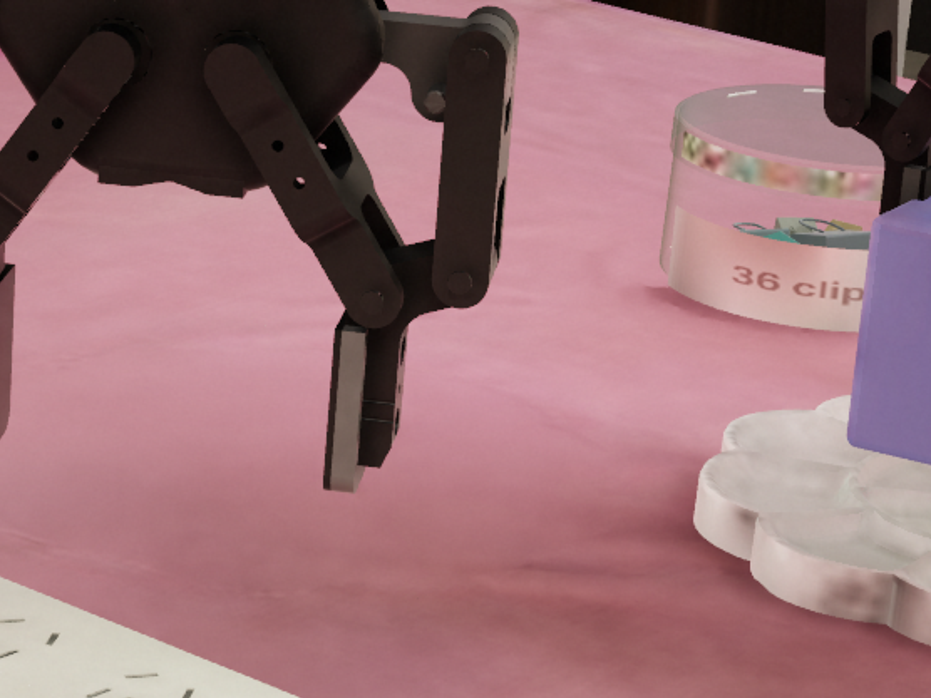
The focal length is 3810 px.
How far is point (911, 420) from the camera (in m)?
1.032
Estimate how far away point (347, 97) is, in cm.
78.9
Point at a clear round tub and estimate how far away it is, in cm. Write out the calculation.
Position in the image: (794, 273)
Edges: (747, 318), (777, 196)
Apparent size = √((777 - 747)² + (318 - 196)²) = 126 px
Physical size ≈ 4.3 cm
Distance = focal length × physical size / apparent size = 3810 × 4.3 / 126 = 130.0 cm
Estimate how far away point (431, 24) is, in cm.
78.6
